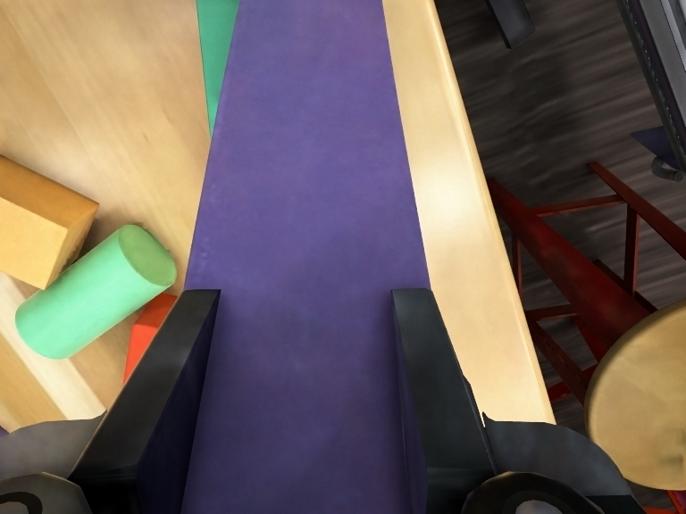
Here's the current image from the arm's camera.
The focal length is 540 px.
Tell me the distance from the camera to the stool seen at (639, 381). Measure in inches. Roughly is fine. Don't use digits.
thirty inches

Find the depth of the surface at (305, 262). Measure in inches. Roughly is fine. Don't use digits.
three inches

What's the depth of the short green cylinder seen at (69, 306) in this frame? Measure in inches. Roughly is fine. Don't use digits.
ten inches

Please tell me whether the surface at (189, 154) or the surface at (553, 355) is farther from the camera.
the surface at (553, 355)

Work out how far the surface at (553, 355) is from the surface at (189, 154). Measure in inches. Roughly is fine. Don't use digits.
thirty-seven inches

